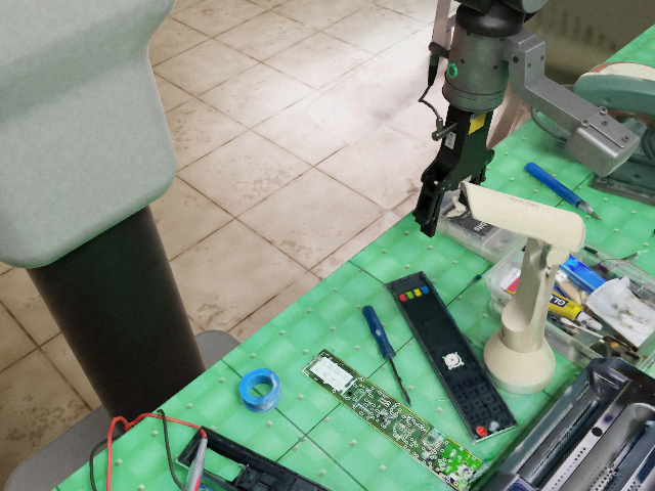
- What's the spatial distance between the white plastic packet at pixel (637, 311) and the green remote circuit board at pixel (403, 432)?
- 263 mm
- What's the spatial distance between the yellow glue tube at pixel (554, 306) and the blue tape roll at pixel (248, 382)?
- 317 mm
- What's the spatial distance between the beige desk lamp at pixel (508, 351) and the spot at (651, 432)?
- 134 mm
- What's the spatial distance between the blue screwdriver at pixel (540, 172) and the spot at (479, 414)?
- 362 mm
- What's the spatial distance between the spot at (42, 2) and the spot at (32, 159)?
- 118 mm
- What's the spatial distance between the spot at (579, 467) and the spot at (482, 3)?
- 371 mm
